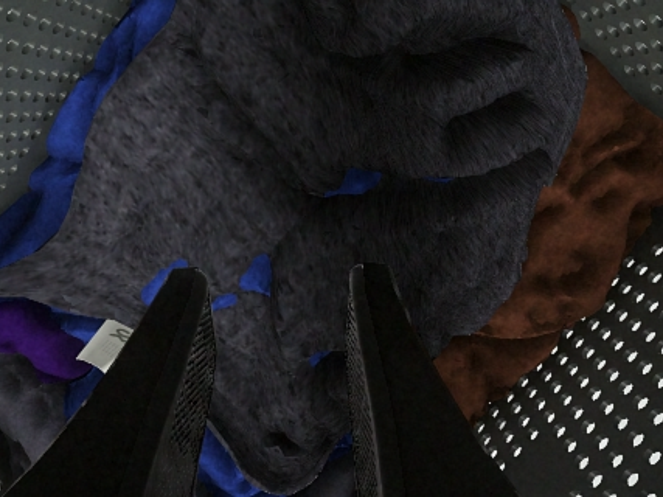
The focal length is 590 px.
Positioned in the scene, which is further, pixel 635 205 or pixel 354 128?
pixel 635 205

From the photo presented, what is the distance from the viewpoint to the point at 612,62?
25.9 cm

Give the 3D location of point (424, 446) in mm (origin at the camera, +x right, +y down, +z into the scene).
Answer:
(12, 25, 73)

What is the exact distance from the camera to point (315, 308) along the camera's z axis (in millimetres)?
244

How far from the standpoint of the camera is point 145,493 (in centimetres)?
6.9

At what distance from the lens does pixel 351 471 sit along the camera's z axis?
27.8 cm

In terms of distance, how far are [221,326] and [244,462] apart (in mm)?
61

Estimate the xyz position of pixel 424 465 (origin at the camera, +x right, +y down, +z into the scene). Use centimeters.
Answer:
(1.1, 2.6, 7.1)

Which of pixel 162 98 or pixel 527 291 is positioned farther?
pixel 527 291

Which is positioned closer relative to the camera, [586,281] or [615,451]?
[615,451]

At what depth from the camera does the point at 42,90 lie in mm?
231

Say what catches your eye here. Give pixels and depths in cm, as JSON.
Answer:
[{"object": "purple cloth", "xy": [45, 351], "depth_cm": 27.2}]

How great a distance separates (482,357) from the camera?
27.7 cm

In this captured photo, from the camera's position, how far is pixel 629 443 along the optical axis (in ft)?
0.677

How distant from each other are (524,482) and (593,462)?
0.107ft

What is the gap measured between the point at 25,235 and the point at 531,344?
0.777ft

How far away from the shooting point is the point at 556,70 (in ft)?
0.678

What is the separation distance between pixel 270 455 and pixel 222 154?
0.137 metres
